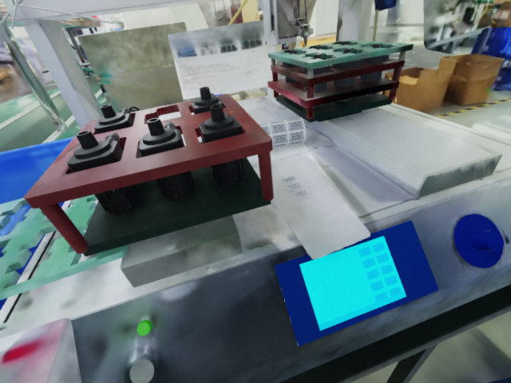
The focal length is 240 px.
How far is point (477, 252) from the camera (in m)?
0.303
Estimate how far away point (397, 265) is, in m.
0.287
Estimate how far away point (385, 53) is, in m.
0.396
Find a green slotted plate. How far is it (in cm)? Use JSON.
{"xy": [362, 47], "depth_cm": 43.7}
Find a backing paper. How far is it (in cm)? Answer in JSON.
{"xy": [321, 230], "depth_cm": 28.6}
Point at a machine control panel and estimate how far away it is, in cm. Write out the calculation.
Position in the image: (399, 264)
Opposite edges: (285, 306), (427, 259)
Span in the image = √((427 − 285)² + (306 − 259)²) = 150 px
True span ≈ 18.2 cm
Distance from the camera = focal length × true span ÷ span in the image = 240 × 18.2 ÷ 150 = 29.1 cm
